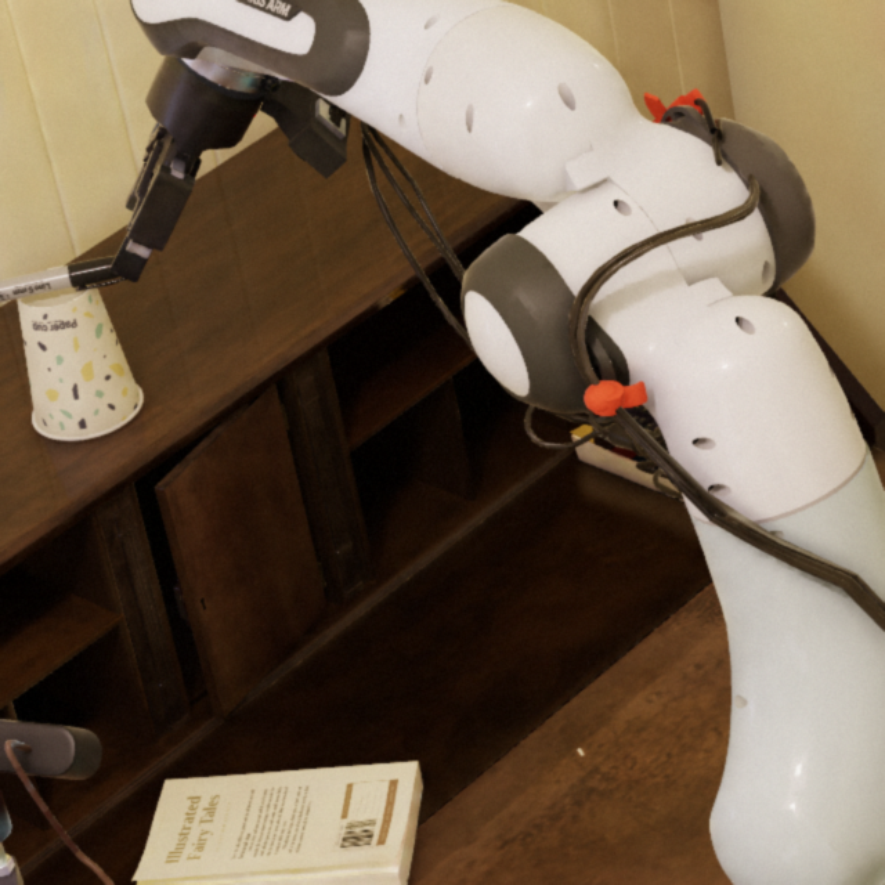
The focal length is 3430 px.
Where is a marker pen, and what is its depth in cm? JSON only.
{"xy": [22, 286], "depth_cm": 255.7}
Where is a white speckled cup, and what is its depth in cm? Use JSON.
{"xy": [100, 390], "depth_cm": 258.7}
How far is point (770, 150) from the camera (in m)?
1.99
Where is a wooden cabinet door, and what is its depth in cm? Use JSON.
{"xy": [259, 522], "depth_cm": 268.9}
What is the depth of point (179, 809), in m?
2.59
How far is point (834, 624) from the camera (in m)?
1.95
